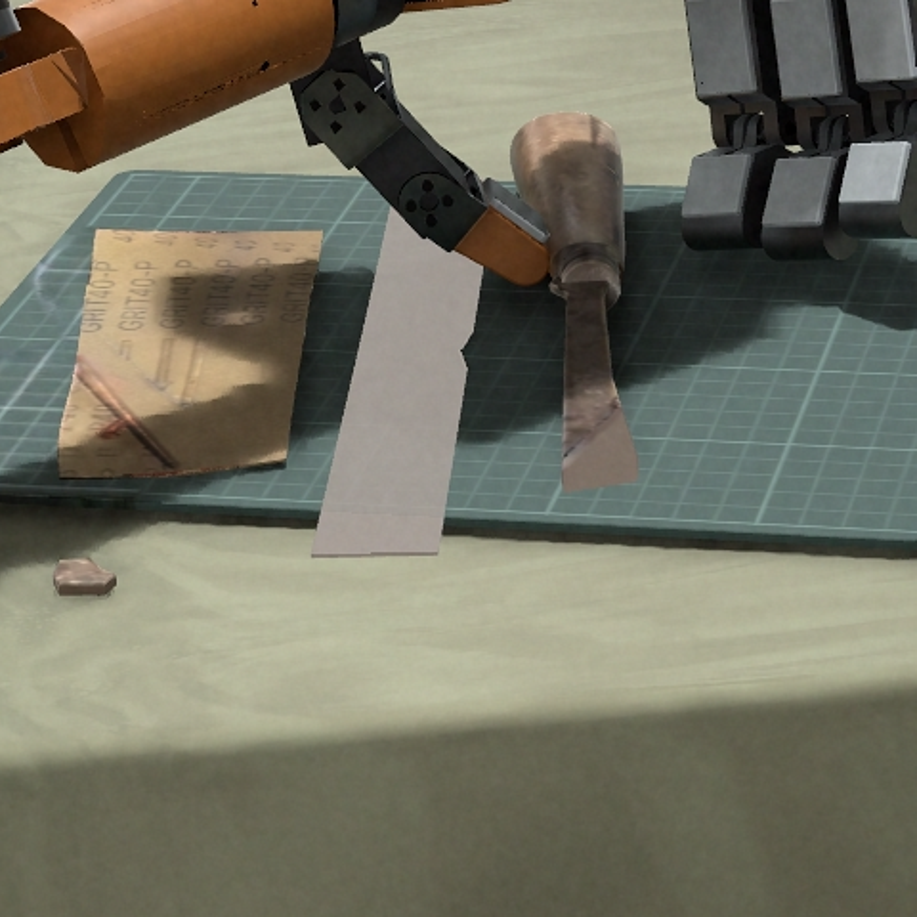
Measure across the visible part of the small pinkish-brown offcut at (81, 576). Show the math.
Real size ~ 1.8 cm
Opposite edges: (53, 576), (116, 576)
Size in pixels = 116 - 53 = 63 px
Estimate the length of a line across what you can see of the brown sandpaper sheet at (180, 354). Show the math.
Real size ~ 7.3 cm
Opposite edges: (76, 354), (301, 356)
Size in pixels = sqrt((301 - 76)**2 + (356 - 354)**2) = 225 px
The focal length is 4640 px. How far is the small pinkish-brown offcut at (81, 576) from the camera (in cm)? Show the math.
Distance from the camera = focal length * real size / size in pixels = 4640 * 1.8 / 63 = 132.6 cm
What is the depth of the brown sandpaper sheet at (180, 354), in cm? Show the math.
Distance from the camera = focal length * real size / size in pixels = 4640 * 7.3 / 225 = 150.5 cm
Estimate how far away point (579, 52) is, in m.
1.785
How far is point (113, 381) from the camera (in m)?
1.465
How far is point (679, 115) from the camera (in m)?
1.706
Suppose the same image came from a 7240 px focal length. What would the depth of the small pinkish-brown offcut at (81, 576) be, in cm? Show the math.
Distance from the camera = focal length * real size / size in pixels = 7240 * 1.8 / 63 = 206.9 cm
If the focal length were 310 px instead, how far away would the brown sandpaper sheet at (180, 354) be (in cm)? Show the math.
Distance from the camera = focal length * real size / size in pixels = 310 * 7.3 / 225 = 10.1 cm
